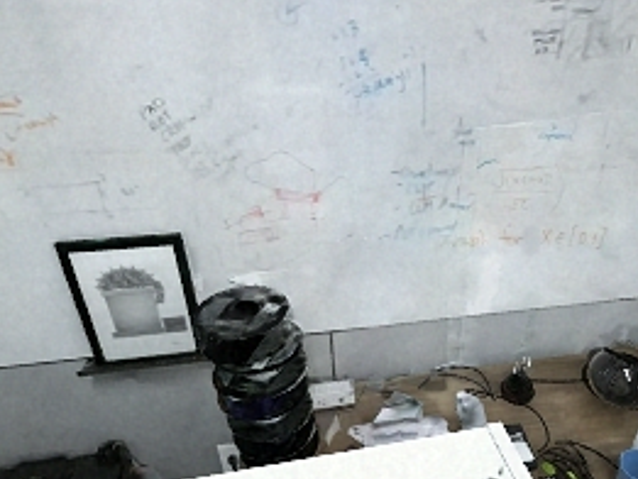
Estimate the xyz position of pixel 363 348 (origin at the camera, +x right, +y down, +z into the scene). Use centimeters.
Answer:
(14.3, 32.2, 133.3)

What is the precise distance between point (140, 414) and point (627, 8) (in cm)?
157.2

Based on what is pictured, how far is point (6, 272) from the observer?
3.876 ft

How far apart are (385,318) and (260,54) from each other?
714 mm

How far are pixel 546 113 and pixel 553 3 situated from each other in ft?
0.726

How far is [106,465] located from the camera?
139.1cm

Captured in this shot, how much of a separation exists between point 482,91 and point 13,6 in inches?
35.11

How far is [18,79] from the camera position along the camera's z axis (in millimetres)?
1013

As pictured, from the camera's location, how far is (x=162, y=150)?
107.6 cm

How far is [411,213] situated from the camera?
1160mm

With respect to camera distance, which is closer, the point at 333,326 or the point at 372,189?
the point at 372,189

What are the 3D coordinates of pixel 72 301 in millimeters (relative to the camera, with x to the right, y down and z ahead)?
(-563, 163, 1222)

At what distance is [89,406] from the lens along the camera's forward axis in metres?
1.366

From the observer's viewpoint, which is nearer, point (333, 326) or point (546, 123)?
point (546, 123)

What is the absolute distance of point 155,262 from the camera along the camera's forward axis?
1.168 metres

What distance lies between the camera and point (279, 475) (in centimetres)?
35.3
